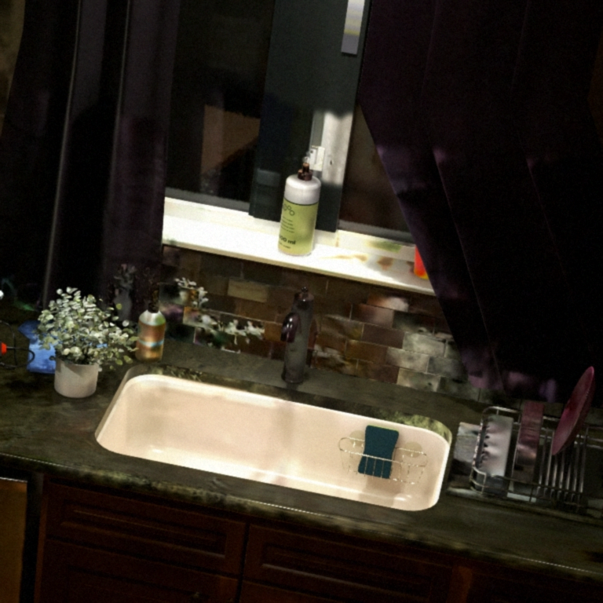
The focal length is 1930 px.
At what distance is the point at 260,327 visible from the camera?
4598mm

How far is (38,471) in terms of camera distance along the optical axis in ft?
13.50

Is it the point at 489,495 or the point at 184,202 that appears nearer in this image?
the point at 489,495

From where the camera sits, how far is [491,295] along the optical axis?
437.4 centimetres

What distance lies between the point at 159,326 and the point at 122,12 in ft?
2.39

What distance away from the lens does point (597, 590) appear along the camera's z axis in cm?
402.9

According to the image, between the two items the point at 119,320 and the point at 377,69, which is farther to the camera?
the point at 119,320

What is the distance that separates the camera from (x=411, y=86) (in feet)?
13.86

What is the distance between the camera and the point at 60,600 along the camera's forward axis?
4265 millimetres

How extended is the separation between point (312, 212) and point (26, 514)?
0.96m

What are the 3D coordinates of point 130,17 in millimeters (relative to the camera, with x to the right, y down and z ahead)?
(-375, -623, 4242)

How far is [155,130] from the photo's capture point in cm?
436.3

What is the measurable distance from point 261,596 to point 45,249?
101.2 cm

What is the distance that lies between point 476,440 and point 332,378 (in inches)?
15.98

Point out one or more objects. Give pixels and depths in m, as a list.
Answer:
- dark pink plate (568, 434): 4.291 m
- large pale green plant (74, 375): 4.319 m
- dish rack (561, 496): 4.216 m
- soap pump bottle (147, 345): 4.512 m

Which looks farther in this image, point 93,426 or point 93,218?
point 93,218

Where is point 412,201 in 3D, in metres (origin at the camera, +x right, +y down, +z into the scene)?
(0.248, -0.224, 4.324)

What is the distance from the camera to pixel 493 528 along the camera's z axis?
4095 mm
